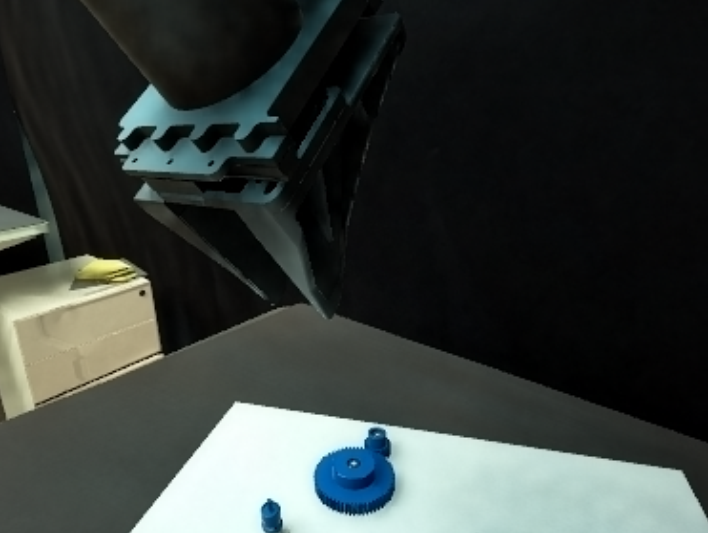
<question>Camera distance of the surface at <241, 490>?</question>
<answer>Looking through the camera, the surface at <241, 490> is about 375 mm away.</answer>
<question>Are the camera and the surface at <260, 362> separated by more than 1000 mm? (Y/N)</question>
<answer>N.</answer>
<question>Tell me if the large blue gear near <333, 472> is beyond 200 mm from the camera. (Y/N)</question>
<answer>Y.</answer>
